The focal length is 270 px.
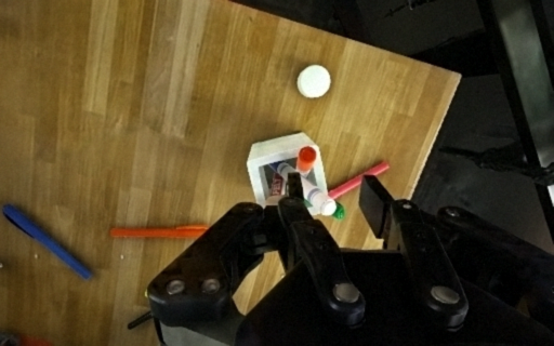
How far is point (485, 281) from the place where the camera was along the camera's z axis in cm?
10.5

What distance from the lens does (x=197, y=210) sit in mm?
362

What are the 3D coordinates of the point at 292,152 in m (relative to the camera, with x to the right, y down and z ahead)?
(0.014, -0.018, 0.249)

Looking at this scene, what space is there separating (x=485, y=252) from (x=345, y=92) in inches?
10.06

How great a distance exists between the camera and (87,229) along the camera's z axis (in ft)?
1.192

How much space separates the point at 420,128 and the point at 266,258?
0.881 feet

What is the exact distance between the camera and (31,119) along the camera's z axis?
324mm

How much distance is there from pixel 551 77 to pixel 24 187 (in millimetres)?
665

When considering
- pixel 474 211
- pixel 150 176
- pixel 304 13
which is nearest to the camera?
pixel 150 176

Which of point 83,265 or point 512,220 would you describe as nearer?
point 83,265

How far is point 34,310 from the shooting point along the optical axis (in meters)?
0.393

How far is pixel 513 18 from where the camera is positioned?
0.312 m

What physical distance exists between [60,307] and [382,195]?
0.483m

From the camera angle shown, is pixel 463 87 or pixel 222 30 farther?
pixel 463 87

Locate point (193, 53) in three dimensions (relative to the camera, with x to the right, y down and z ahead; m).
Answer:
(-0.096, -0.137, 0.312)

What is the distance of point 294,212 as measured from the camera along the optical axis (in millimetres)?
116

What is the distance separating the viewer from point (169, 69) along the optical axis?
12.43 inches
